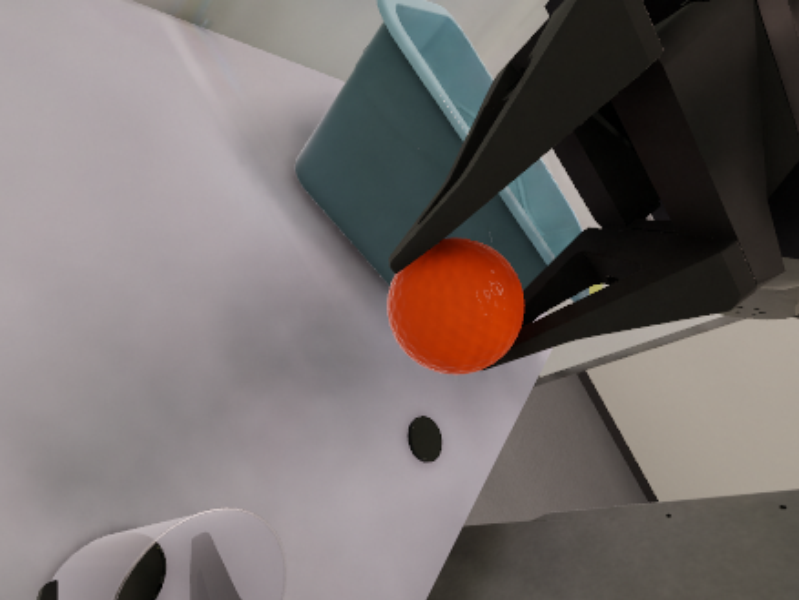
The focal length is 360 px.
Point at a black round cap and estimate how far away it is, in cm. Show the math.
Position in the image: (418, 436)
Opposite edges: (424, 415), (424, 462)
Span in the image = 462 - 415 = 47 px
Actual span ≈ 4.7 cm
Depth = focal length · actual span / span in the image = 360 · 4.7 / 47 = 36.0 cm
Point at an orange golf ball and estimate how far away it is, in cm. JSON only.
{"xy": [451, 298], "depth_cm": 9.5}
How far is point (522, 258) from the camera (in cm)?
35.1
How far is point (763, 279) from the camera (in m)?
0.10
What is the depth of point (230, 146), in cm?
34.1
